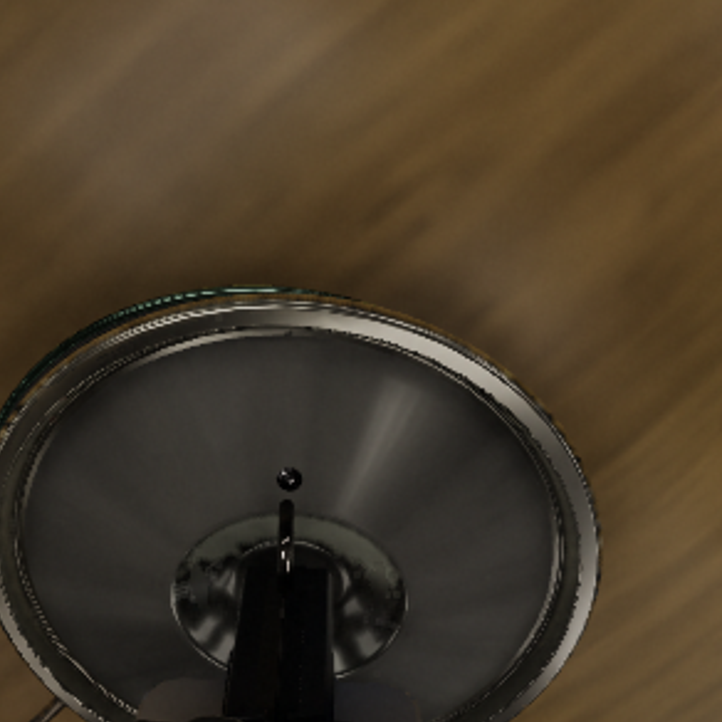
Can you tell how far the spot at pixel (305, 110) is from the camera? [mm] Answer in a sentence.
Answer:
The spot at pixel (305, 110) appears at a camera distance of 133 mm.
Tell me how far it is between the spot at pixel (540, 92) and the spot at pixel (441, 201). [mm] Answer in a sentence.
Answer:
A string stretched from the spot at pixel (540, 92) to the spot at pixel (441, 201) would measure 30 mm.
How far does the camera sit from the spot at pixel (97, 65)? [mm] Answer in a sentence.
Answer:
In camera coordinates, the spot at pixel (97, 65) has a depth of 127 mm.
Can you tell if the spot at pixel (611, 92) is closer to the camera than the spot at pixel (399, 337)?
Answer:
No
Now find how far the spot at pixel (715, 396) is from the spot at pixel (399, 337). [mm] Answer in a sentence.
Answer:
Going straight from the spot at pixel (399, 337) to the spot at pixel (715, 396) covers 96 mm.
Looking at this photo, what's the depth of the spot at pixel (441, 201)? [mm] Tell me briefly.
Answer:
The spot at pixel (441, 201) sits 141 mm from the camera.
